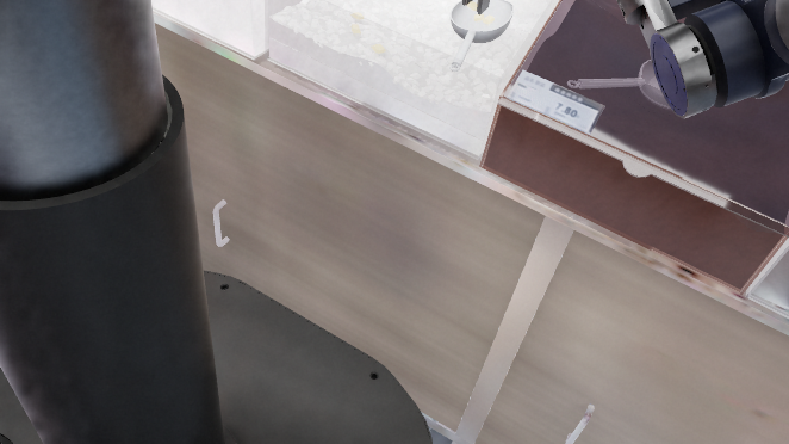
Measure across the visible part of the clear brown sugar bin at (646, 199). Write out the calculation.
Actual size ~ 33.7 cm
Edges: (487, 138), (765, 266)
Apparent size = sqrt((765 - 487)**2 + (266 - 138)**2) = 306 px
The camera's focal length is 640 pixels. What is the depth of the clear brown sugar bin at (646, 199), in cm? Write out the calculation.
Distance = focal length * actual size / apparent size = 640 * 33.7 / 306 = 70.5 cm
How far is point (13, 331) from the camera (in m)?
0.419
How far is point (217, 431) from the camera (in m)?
0.684
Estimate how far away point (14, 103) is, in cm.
31.1
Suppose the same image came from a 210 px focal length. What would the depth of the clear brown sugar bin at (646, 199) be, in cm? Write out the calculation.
Distance = focal length * actual size / apparent size = 210 * 33.7 / 306 = 23.1 cm
